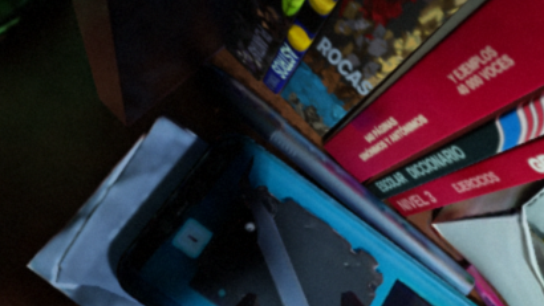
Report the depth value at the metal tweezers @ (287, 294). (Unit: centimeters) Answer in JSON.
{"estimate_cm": 21}
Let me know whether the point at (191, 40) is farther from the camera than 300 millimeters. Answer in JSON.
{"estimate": false}
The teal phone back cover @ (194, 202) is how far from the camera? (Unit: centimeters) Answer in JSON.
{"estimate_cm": 22}
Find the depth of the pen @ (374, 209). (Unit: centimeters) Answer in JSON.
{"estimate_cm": 23}
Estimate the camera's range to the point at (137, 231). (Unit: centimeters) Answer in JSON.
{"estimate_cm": 21}
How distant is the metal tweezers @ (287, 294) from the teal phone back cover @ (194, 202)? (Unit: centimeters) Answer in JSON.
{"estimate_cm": 5}
